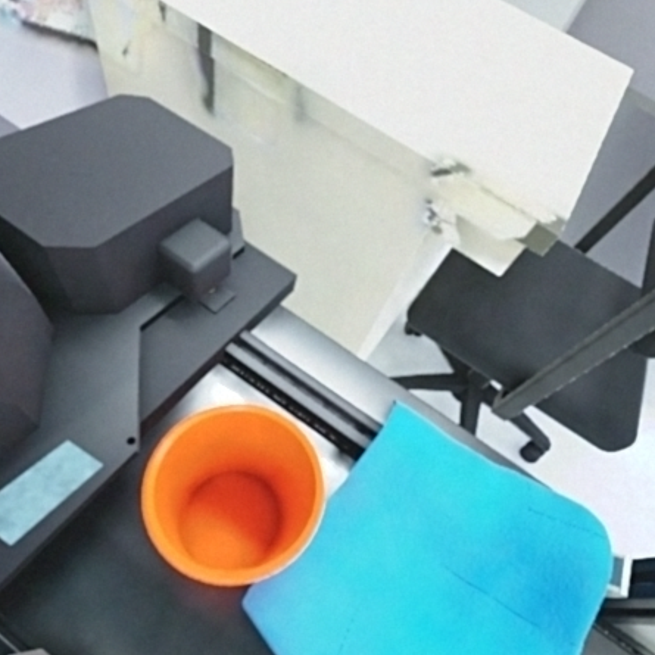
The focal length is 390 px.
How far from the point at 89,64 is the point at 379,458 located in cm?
77.3

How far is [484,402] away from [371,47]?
2.678 feet

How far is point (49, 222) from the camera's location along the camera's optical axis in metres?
0.172

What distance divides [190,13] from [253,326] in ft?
1.619

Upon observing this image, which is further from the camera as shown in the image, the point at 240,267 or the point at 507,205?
the point at 507,205

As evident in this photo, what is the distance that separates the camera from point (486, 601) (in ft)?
0.547

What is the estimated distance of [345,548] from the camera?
6.71 inches

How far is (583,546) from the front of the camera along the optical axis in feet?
0.512

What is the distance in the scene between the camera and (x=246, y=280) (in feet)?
0.805

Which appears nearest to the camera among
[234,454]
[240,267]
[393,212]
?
[234,454]

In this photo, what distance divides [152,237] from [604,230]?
1.007 meters

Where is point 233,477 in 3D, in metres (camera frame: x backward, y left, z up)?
(-0.194, 0.049, -0.078)

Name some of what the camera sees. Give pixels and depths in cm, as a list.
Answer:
- orange-red cup (222,479): 19.2 cm
- desk chair (586,355): 54.8 cm
- blue towel (423,568): 17.2 cm

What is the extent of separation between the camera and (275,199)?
642 mm

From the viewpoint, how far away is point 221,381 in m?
0.229

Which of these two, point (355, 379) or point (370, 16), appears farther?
point (370, 16)

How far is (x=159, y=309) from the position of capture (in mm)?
212

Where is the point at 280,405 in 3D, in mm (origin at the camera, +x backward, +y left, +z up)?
(-225, 28, -47)
